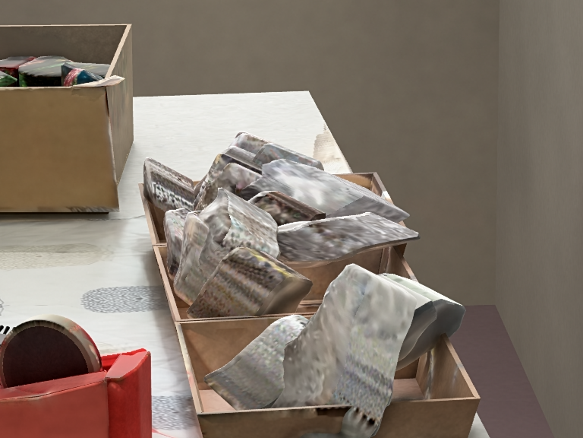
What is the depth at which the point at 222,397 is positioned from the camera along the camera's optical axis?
2421 millimetres

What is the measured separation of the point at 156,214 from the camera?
300.2 cm

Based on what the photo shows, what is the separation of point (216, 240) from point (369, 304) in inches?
12.40

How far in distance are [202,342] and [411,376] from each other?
194mm

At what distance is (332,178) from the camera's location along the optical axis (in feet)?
9.263

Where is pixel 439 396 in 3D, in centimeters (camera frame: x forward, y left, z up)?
(246.8, -12.9, -15.5)

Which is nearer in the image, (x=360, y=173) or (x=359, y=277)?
(x=359, y=277)

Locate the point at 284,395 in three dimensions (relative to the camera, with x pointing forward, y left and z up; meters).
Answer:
(2.393, 0.006, -0.150)

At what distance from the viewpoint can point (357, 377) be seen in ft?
7.643

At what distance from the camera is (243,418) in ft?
7.607

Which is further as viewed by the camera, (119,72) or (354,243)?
(119,72)

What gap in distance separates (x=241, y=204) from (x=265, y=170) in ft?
0.592

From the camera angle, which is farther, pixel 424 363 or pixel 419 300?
pixel 424 363

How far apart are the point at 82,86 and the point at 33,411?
2.556 feet

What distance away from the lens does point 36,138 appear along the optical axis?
121.43 inches

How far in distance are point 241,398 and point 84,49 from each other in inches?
42.11

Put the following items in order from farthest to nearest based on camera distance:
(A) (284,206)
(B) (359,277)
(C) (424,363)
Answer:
(A) (284,206), (C) (424,363), (B) (359,277)

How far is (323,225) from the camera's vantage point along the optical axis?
105.52 inches

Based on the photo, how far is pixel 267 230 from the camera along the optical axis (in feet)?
8.637

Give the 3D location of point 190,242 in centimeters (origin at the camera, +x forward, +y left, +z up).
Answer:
(264.1, 9.5, -2.2)

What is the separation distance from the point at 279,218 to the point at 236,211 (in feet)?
0.440

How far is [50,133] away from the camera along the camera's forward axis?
10.118 feet

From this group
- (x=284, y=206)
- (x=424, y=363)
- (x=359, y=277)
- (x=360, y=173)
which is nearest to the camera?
(x=359, y=277)
